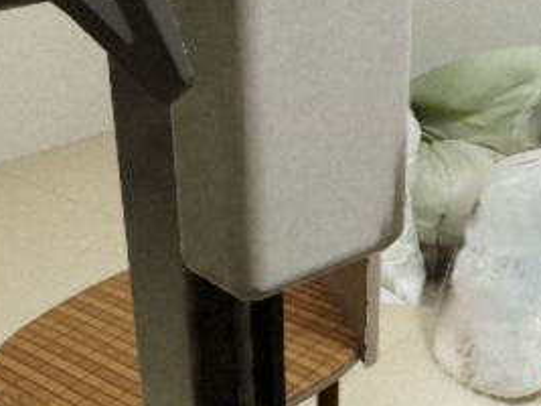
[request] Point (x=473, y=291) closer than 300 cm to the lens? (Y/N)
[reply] Y.
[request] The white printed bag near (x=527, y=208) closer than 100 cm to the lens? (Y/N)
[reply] N.
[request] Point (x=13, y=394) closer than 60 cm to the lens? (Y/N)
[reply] N.
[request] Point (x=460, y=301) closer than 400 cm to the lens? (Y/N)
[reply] Y.
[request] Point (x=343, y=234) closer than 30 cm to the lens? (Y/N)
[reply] N.
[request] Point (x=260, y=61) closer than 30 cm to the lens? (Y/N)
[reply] N.
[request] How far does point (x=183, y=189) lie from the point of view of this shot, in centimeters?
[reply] 62.8
